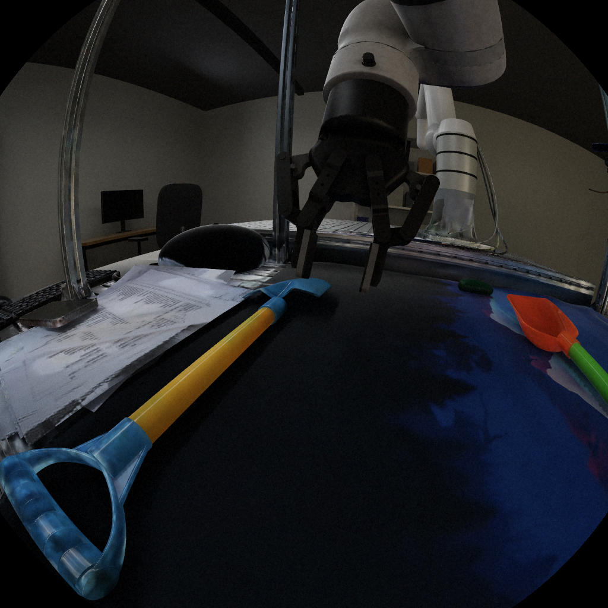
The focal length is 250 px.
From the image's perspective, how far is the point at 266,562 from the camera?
0.06m

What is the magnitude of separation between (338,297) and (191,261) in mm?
252

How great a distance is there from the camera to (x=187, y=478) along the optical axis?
95 millimetres

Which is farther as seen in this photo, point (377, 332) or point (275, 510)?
point (377, 332)

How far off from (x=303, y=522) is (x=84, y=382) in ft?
0.57

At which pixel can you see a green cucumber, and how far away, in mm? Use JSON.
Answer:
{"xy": [478, 288], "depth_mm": 396}

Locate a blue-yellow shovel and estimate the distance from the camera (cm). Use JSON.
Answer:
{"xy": [138, 439], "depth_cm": 9.2}

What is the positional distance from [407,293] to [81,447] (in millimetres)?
423

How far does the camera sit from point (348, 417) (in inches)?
5.68

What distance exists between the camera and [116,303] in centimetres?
27.5

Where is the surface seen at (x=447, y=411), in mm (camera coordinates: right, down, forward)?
(98, 73, 143)

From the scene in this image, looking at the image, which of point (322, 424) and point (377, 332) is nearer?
point (322, 424)

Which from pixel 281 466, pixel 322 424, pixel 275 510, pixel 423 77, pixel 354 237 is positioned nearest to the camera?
pixel 275 510

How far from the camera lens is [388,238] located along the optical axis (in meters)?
0.17

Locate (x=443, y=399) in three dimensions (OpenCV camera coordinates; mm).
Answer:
(100, 68, 155)

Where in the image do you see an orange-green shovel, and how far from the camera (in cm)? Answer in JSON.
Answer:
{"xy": [529, 316], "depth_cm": 24.7}

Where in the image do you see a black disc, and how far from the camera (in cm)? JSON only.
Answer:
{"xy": [207, 254], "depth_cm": 40.6}

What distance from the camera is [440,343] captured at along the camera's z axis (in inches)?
9.14

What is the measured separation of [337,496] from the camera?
0.09m

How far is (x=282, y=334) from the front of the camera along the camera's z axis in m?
0.24

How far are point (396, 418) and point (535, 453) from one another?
102mm
